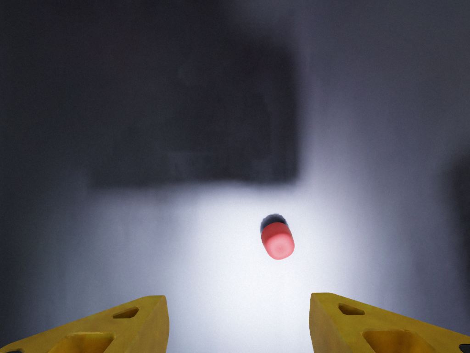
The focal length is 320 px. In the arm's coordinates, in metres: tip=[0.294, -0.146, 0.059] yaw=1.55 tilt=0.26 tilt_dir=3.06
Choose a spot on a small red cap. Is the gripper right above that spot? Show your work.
Small red cap: at (272, 241)
Spot straight below the gripper: (234, 225)
Offset right in the picture ≈ 0.018 m
Offset up in the picture ≈ -0.004 m
Picture right, in the arm's axes = (cos(yaw), sin(yaw)) = (cos(1.55), sin(1.55)) = (0.021, 1.000)
Picture up, in the arm's axes = (-sin(yaw), cos(yaw)) = (-1.000, 0.021)
Move = offset right × picture right + offset up × picture up = 0.018 × (0.021, 1.000) + (-0.004) × (-1.000, 0.021) = (0.004, 0.018) m
New position = tip + move = (0.294, -0.146) + (0.004, 0.018) = (0.298, -0.128) m
Distance to move = √(0.004² + 0.018²) = 0.018 m
Lined up (within 0.02 m)? 0.018 < 0.02, so yes
